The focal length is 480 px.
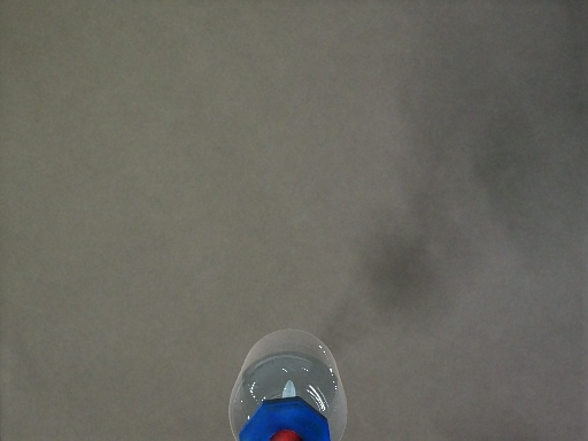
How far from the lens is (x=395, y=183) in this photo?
0.286 m

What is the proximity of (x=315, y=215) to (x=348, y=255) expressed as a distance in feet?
0.101

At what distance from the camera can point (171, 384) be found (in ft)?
0.928

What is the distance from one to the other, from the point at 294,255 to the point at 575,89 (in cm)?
19.4

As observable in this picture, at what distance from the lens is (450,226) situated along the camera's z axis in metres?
0.285

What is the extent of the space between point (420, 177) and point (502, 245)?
0.062 meters

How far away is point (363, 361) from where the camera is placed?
28.2 centimetres

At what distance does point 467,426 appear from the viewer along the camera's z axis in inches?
11.05

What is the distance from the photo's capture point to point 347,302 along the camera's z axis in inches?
11.16

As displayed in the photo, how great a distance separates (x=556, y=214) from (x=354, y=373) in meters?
0.152

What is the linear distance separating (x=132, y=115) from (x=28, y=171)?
0.232 feet

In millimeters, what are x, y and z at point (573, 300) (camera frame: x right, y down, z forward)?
(164, 47, 283)

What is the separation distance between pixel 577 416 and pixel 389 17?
25.9 centimetres

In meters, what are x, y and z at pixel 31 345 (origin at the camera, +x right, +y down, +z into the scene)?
(-0.155, 0.073, 0.284)

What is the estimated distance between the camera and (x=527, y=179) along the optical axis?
28.5 cm

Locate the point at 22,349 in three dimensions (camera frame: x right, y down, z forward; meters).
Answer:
(-0.160, 0.076, 0.284)

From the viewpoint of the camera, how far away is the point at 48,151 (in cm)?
28.8

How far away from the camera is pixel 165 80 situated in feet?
0.947
